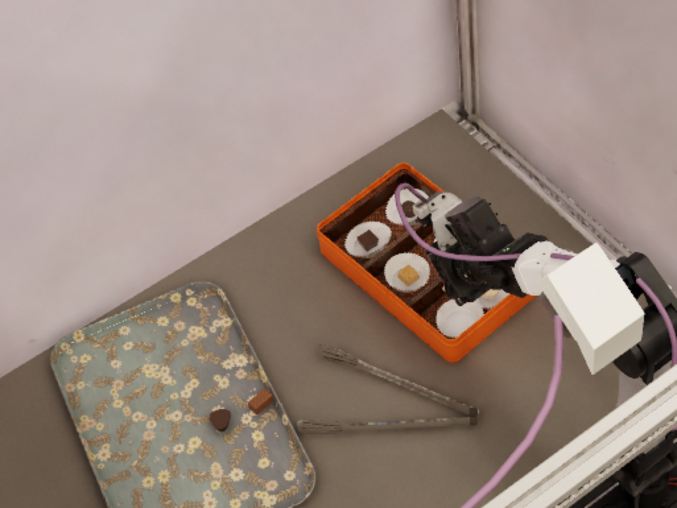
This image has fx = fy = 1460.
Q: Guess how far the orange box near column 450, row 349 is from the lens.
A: About 2.22 metres
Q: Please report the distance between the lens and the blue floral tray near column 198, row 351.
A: About 2.30 metres
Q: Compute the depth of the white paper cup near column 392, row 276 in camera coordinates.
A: About 2.34 metres
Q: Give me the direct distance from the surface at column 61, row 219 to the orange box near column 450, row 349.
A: About 0.61 metres
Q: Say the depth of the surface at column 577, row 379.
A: About 2.20 metres
